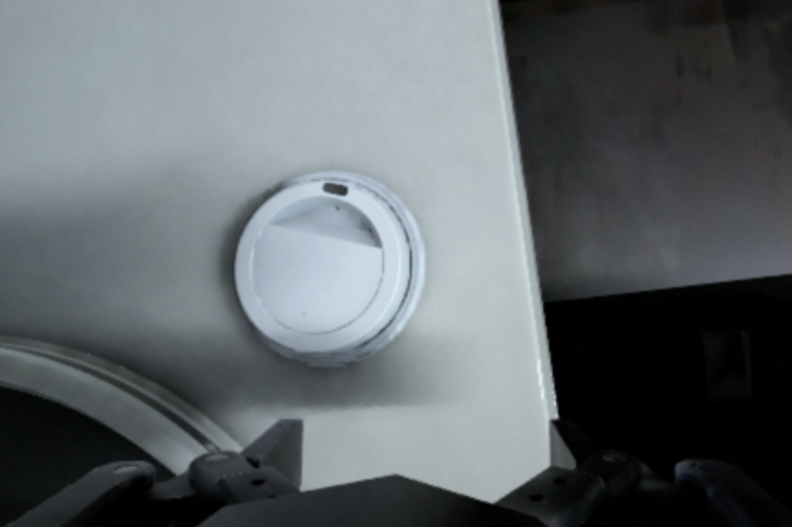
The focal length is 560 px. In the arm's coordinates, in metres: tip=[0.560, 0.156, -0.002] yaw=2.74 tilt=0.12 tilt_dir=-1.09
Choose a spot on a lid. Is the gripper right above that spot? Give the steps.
Lid: pixel (366, 288)
Where the gripper would land: (449, 402)
Error right in the image ~ -0.035 m
Error up in the image ~ 0.050 m
Image right, in the arm's axes = (cos(yaw), sin(yaw)) = (cos(2.74), sin(2.74)) = (-0.920, 0.391)
Image up, in the arm's axes = (-sin(yaw), cos(yaw)) = (-0.391, -0.920)
Move = error right * image right + error up * image up = -0.035 * (-0.920, 0.391) + 0.050 * (-0.391, -0.920) = (0.013, -0.060) m
Target = tip + move = (0.560, 0.156) + (0.013, -0.060) = (0.573, 0.096) m
Length of the move = sqrt(0.013**2 + (-0.060)**2) = 0.061 m
Lined up (within 0.02 m)? 0.061 >= 0.02, so no
